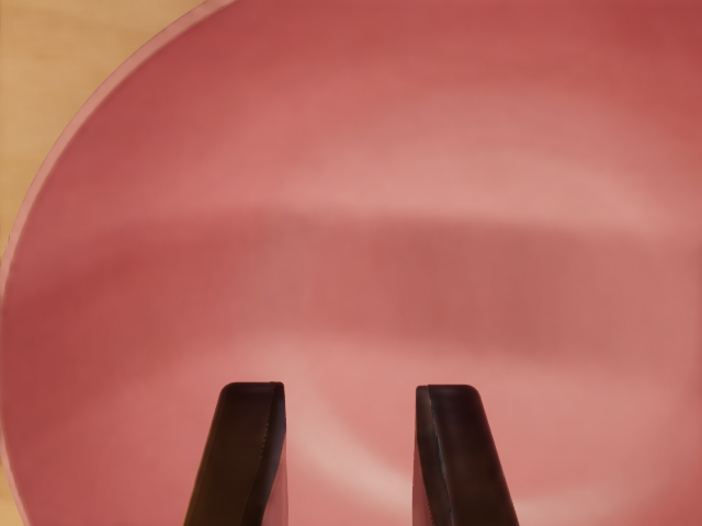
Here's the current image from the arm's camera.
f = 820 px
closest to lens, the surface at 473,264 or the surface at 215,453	the surface at 215,453
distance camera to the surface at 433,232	183 millimeters
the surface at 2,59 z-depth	195 millimeters
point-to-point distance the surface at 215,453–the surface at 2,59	148 millimeters
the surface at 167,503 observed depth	184 millimeters
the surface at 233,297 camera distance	191 millimeters
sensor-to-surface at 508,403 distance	195 millimeters
